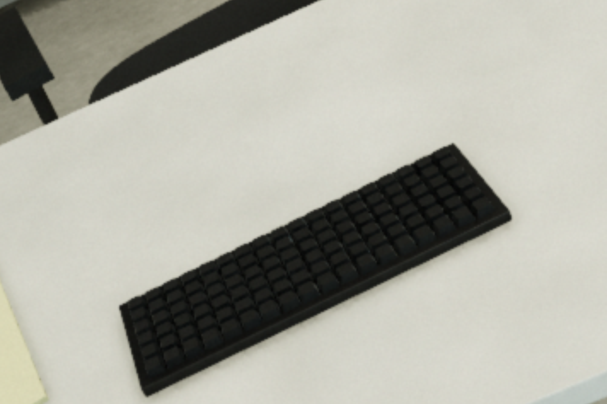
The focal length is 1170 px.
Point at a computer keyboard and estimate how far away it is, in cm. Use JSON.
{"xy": [362, 241], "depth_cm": 106.1}
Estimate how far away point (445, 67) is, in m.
1.247
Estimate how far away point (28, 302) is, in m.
1.218
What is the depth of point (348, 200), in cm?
110.6
